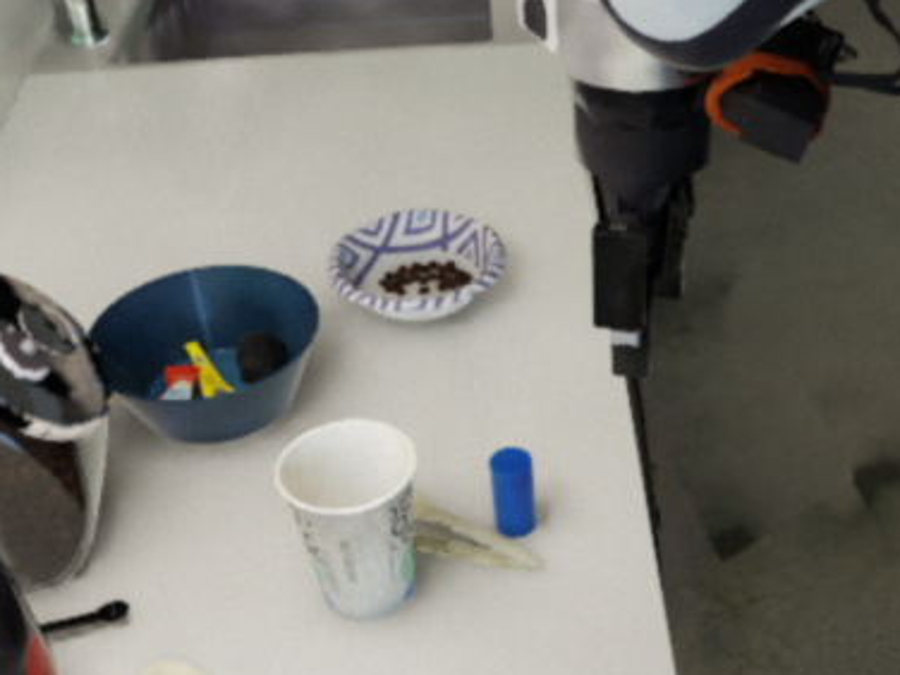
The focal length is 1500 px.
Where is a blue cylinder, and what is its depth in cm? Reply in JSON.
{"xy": [515, 511], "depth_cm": 104.0}
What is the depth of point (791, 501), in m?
2.38
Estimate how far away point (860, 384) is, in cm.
261.0
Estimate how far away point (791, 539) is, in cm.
231.5
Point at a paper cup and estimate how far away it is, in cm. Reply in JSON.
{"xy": [343, 534], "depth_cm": 93.3}
